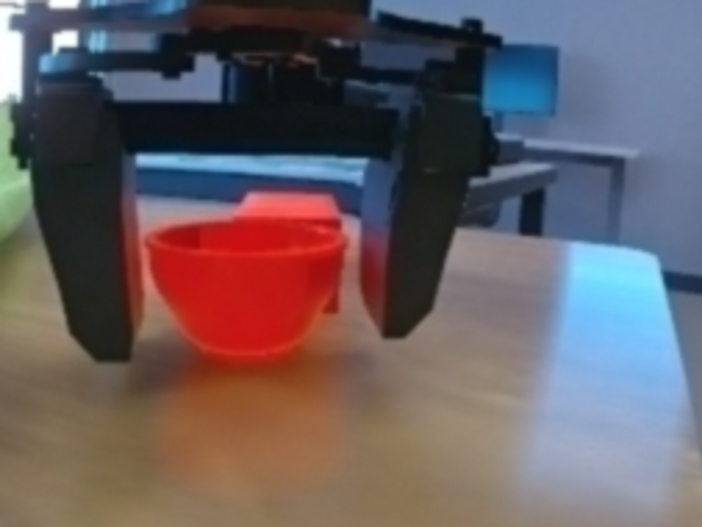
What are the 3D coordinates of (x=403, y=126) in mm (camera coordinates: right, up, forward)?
(10, 27, 132)

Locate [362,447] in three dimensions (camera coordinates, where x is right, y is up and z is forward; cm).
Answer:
(0.2, -3.1, 11.4)

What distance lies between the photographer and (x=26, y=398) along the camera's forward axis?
126 millimetres

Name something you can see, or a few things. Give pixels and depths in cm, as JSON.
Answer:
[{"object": "red bowl", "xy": [237, 289], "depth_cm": 13.8}]

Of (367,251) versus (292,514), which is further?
(367,251)

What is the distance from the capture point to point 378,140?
0.460ft

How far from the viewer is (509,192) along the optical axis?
61.6 centimetres

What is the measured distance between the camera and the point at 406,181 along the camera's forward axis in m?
0.133

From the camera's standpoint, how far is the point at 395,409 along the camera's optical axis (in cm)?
13.1

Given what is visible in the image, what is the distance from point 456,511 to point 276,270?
0.063 metres

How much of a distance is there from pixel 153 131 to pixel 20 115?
0.026m

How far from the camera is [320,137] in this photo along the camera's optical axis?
0.137 meters

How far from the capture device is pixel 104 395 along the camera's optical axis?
0.428ft

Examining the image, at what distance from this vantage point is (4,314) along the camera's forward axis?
0.588ft

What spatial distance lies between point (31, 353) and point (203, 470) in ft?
0.232

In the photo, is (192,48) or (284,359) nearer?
(192,48)

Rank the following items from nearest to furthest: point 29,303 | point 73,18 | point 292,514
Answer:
1. point 292,514
2. point 73,18
3. point 29,303

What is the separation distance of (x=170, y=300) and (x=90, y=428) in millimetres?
38
